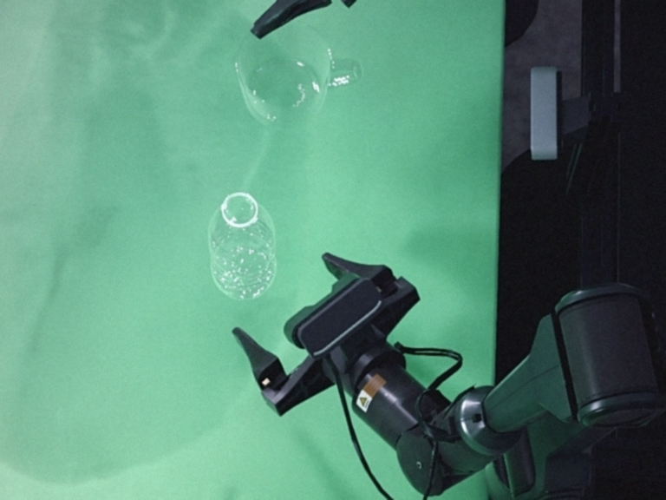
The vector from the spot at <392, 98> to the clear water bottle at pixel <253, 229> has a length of 0.27 meters.
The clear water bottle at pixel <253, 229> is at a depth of 1.97 meters.
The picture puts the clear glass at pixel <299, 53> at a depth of 2.16 meters.
